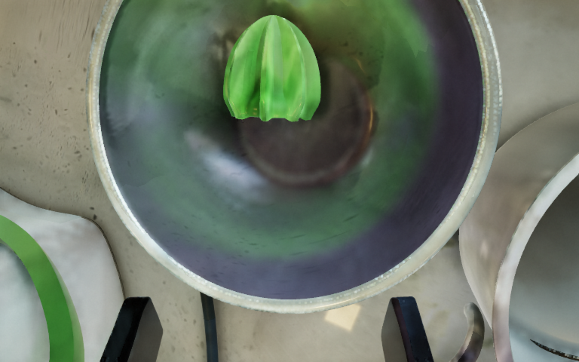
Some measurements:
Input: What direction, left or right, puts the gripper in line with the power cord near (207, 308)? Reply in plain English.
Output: Going by the photo, left.
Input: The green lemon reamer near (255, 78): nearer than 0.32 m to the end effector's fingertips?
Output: yes
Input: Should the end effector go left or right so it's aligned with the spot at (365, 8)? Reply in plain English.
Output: Right, judging by the image.
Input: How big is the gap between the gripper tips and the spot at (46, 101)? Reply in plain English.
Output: My estimate: 0.263 m.
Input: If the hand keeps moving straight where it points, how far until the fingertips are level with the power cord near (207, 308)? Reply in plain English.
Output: Around 0.087 m forward.
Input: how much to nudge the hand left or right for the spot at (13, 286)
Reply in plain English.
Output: Estimate: 0.142 m left.
